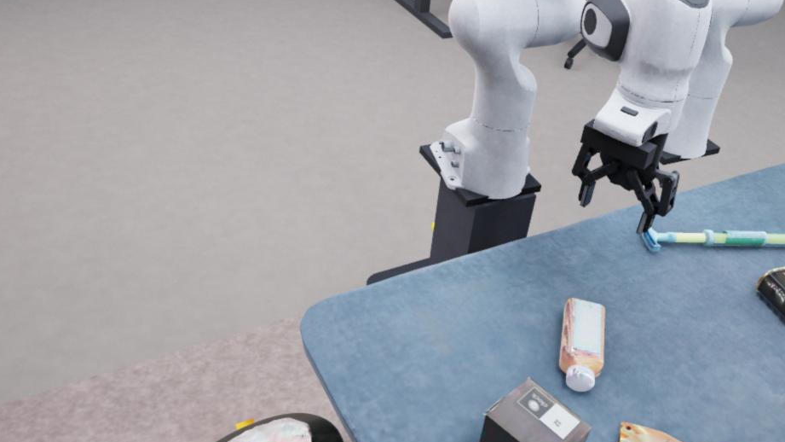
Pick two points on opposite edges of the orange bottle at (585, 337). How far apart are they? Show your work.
True size ≈ 6.3 cm
Edges: (561, 335), (604, 339)
Size in the image = √((604 - 561)² + (339 - 335)²) = 43 px
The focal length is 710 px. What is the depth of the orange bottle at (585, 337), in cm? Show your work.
Distance = focal length × true size / size in the image = 710 × 6.3 / 43 = 104.0 cm
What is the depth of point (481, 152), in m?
1.320
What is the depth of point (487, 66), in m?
1.202
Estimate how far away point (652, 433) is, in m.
0.970
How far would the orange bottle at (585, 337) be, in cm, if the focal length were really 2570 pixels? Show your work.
Distance = focal length × true size / size in the image = 2570 × 6.3 / 43 = 376.5 cm
